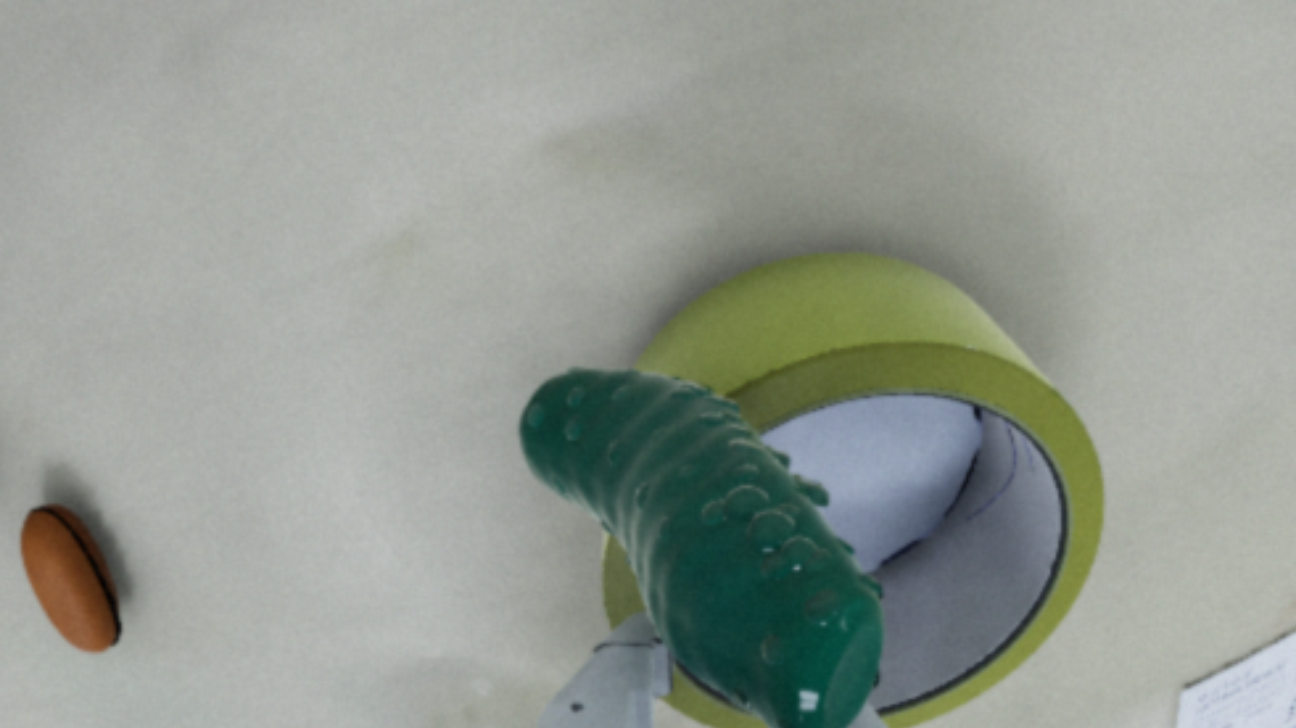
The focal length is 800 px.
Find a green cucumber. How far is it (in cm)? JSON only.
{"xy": [756, 626], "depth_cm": 7.1}
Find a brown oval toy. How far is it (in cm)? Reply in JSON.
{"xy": [85, 597], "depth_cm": 18.2}
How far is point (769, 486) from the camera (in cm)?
8.0
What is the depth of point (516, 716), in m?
0.226
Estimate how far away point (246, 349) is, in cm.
16.9
